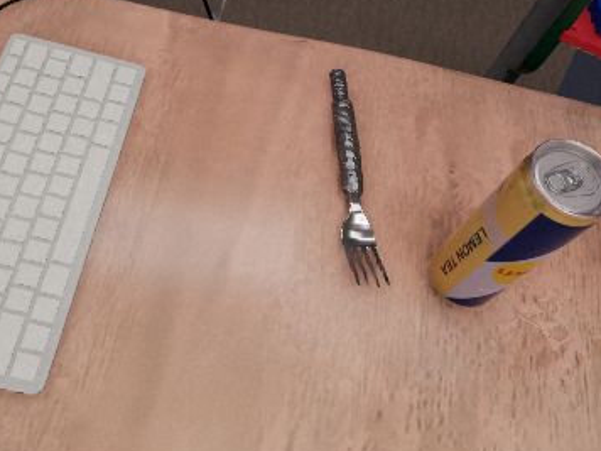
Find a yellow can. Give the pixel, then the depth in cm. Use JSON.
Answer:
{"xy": [505, 225], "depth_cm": 36.6}

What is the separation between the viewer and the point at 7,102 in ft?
1.479

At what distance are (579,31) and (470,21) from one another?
121.2 cm

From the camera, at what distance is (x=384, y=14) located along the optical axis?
5.503 ft

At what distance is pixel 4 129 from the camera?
1.440 feet

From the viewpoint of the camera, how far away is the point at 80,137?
45.4 centimetres

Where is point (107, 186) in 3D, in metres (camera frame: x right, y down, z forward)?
(-0.144, -0.029, 0.442)

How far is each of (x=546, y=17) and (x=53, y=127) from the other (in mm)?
780

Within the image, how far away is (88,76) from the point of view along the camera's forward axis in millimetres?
481

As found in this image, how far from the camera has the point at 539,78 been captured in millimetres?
1677

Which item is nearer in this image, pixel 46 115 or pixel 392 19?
pixel 46 115

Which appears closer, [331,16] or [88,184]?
[88,184]

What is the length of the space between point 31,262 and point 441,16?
1.557 metres

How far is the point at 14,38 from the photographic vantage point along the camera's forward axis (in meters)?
0.479

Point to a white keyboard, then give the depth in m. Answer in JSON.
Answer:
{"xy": [63, 100], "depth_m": 0.463}

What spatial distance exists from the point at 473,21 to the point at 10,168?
1.567 metres

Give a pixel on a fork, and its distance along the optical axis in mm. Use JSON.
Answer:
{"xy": [362, 237], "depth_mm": 467}

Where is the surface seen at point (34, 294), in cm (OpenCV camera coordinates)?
(-17.7, 4.6, 39.2)

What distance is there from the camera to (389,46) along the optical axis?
1624 millimetres

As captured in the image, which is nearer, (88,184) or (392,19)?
(88,184)
